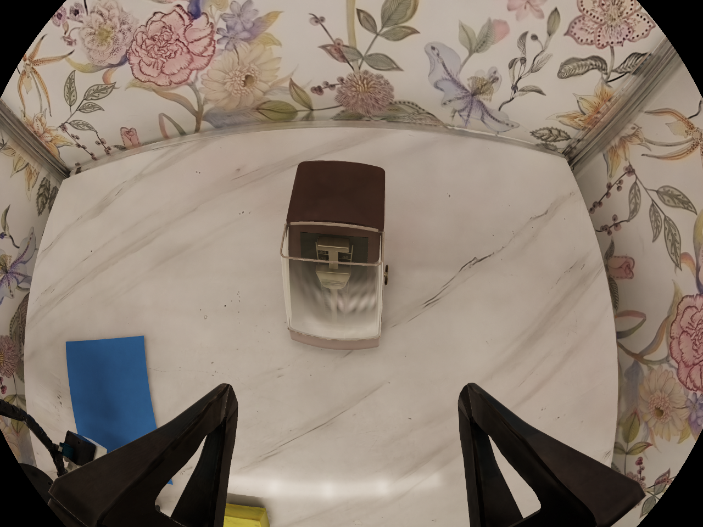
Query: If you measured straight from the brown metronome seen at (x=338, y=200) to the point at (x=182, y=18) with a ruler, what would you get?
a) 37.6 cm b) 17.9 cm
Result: a) 37.6 cm
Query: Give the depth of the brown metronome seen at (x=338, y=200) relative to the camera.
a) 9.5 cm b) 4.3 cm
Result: a) 9.5 cm
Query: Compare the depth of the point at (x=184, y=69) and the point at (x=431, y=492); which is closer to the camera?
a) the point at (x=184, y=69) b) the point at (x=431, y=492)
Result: b) the point at (x=431, y=492)
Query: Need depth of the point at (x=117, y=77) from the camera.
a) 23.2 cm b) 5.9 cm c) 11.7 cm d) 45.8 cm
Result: a) 23.2 cm
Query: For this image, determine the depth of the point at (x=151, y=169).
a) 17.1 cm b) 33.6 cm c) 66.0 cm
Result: b) 33.6 cm
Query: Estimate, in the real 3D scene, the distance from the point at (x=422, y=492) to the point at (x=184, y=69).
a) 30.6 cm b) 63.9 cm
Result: b) 63.9 cm
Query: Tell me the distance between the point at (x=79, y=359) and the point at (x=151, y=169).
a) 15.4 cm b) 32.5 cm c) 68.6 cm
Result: b) 32.5 cm
